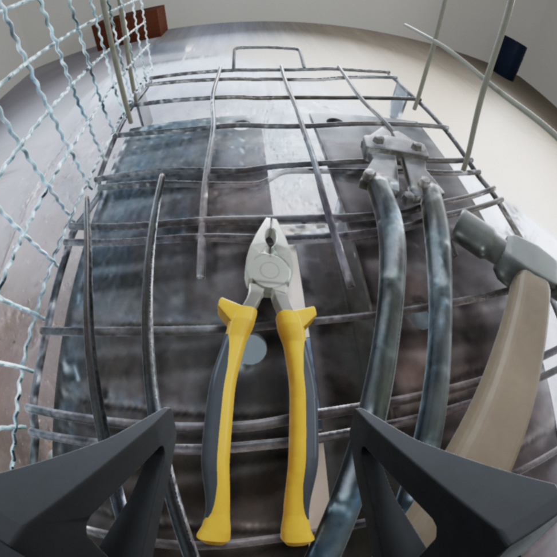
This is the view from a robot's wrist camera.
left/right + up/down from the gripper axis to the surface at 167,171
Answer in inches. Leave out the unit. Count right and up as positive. [-3.5, 4.2]
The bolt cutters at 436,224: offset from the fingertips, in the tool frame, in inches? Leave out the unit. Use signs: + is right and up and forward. [4.7, 2.6, 3.9]
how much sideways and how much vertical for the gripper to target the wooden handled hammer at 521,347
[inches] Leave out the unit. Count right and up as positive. [5.8, 0.2]
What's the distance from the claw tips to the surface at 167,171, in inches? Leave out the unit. 9.0
